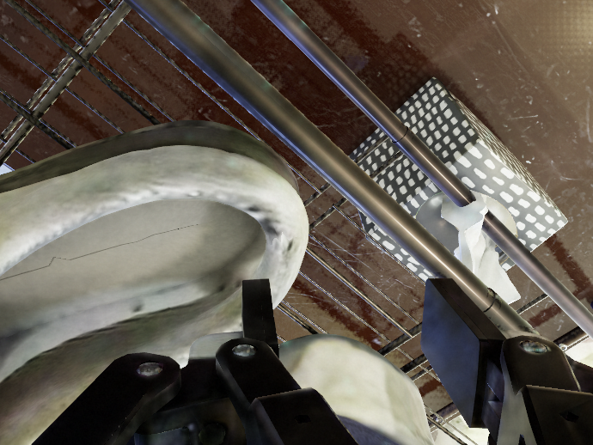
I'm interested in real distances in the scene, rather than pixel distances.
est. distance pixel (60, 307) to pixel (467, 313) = 17 centimeters
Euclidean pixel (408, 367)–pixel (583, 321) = 29 centimeters
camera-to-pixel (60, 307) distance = 24 centimeters
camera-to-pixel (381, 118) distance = 41 centimeters
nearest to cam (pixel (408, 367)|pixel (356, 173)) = pixel (356, 173)
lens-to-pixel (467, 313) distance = 15 centimeters
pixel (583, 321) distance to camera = 53 centimeters
